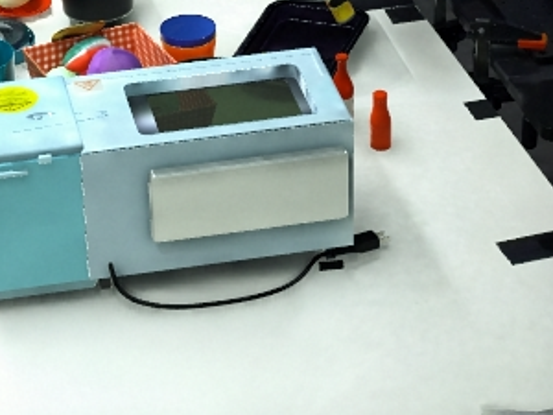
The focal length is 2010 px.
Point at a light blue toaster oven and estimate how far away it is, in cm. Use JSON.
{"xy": [35, 142], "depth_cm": 227.1}
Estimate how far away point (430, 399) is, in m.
2.16
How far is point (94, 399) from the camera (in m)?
2.19
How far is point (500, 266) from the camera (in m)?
2.37
